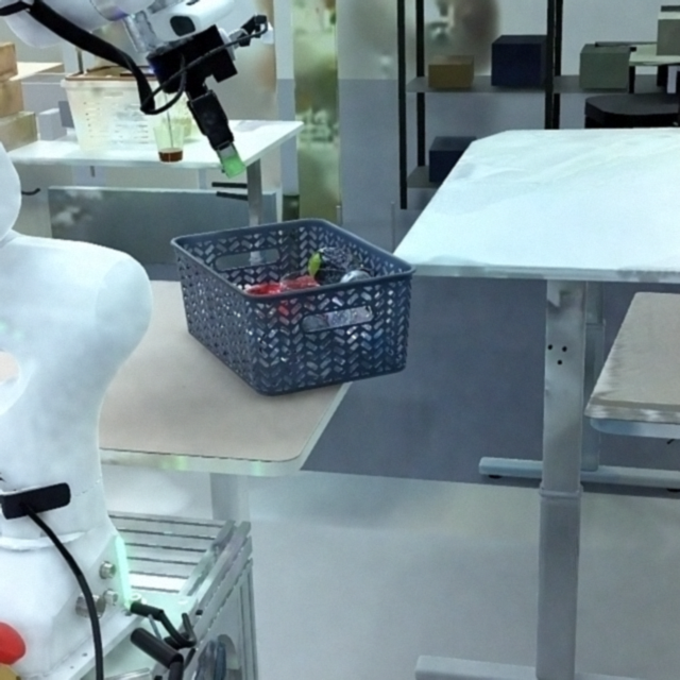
### In terms of distance to the camera, which is greater: the spot at pixel (189,630) or the blue-grey basket near (356,366)?
The blue-grey basket near (356,366), I'd say.

### From where the camera is, is the spot at pixel (499,502) the more distant one compared to the spot at pixel (113,11)? Yes or no?
yes

### Estimate how far from the lens the spot at pixel (194,61) is.
1.4 m or so.

### Tell me the distance from the camera to the spot at pixel (313,607).
2.7 m from the camera.

### Distance of the spot at pixel (324,538) from the lens?
It's roughly 3.0 m from the lens.

